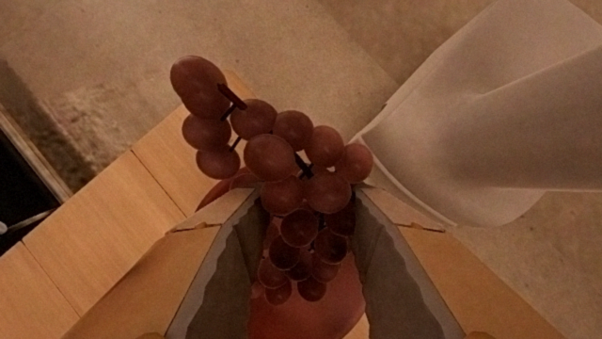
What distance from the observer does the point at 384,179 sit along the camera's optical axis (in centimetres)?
53.4

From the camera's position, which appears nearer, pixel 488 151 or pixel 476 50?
pixel 488 151

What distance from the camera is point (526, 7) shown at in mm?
383

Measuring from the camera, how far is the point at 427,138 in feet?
1.203

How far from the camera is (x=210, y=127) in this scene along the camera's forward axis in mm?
68

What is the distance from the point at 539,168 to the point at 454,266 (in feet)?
1.056

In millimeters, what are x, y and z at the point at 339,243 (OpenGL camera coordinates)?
(19, -36, -87)

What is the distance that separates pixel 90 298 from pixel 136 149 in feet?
0.530

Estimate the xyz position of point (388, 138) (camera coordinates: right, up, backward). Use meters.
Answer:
(0.204, 0.072, -0.415)

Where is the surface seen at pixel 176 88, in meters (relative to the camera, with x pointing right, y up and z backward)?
(-0.043, 0.028, -0.061)

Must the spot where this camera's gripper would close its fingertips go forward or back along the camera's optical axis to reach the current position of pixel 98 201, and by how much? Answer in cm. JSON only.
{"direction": "forward", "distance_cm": 9.6}

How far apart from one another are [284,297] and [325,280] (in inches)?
1.38

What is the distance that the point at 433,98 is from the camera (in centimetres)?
37.8

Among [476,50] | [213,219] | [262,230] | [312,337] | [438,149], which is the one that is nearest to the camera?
[213,219]

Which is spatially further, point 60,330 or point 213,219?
point 60,330

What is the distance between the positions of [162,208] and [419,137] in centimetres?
45.9

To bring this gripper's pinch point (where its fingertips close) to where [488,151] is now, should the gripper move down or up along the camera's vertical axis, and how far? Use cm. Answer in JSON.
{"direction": "up", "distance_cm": 3.9}

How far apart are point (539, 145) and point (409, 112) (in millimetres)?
203

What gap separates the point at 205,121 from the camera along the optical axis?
0.224 feet

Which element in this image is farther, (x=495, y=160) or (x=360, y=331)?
(x=495, y=160)

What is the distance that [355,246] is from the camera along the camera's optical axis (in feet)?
0.250

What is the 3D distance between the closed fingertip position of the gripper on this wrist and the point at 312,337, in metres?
0.116

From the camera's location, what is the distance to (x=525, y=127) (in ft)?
0.716

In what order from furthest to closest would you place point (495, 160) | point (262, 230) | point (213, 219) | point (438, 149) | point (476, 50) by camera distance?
point (476, 50) → point (438, 149) → point (495, 160) → point (262, 230) → point (213, 219)

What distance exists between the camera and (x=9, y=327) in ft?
0.600

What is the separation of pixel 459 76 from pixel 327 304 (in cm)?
50.3

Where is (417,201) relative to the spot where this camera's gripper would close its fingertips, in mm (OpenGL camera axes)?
(321, -78, -395)
